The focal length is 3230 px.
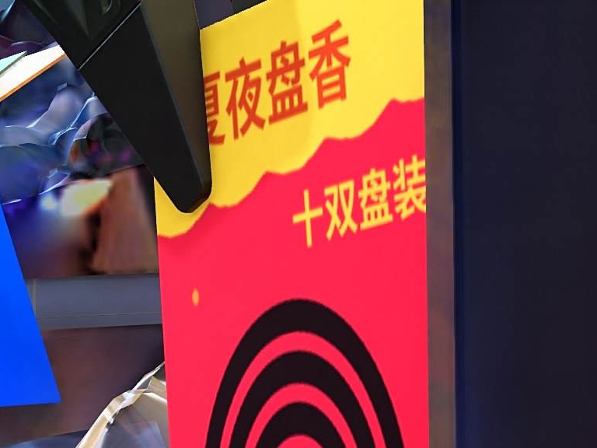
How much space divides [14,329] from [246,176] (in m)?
0.74

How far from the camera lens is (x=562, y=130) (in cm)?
35.2

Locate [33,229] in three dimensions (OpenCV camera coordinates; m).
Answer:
(-0.131, 0.003, 1.602)

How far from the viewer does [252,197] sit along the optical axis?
0.54 metres

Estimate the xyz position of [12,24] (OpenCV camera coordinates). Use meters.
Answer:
(-0.159, -0.111, 1.796)

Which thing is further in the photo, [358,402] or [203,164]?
[203,164]

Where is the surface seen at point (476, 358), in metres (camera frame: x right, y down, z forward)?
(0.020, 0.015, 0.358)

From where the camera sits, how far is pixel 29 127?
1.67m

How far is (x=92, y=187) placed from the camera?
160.0cm

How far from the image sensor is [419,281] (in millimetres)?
491

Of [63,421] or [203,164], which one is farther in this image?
[63,421]

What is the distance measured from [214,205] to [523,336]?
0.657 ft

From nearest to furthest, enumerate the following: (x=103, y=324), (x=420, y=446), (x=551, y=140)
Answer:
(x=551, y=140)
(x=420, y=446)
(x=103, y=324)

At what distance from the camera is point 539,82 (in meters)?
0.35

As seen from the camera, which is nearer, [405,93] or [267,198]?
[405,93]

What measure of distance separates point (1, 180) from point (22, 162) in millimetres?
14

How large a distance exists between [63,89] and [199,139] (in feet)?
3.69

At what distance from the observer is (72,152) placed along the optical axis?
1611 millimetres

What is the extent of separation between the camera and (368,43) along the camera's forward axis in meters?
0.51

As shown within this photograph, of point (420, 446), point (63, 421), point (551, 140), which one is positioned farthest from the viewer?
point (63, 421)

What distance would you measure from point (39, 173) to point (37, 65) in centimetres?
22.3

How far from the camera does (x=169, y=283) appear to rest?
569mm

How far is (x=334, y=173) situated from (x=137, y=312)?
3.410 ft
